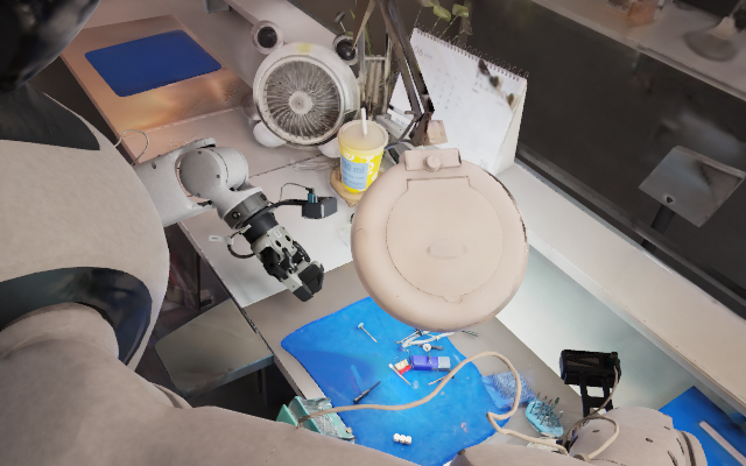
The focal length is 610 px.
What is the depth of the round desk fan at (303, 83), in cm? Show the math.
Real size: about 23.1 cm
Opposite edges: (294, 147), (309, 42)
Apparent size = sqrt((309 - 294)^2 + (147 - 42)^2) = 106 px
Distance from the camera = focal length * real size / apparent size = 610 * 23.1 / 106 = 132.9 cm
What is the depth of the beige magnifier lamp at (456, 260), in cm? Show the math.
Real size: about 22.4 cm
Opposite edges: (375, 179), (504, 308)
Apparent size = sqrt((504 - 375)^2 + (308 - 179)^2) = 182 px
Distance from the camera = focal length * real size / apparent size = 610 * 22.4 / 182 = 75.1 cm
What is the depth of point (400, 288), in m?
0.722
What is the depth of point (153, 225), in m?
0.535
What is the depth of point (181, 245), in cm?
158.7
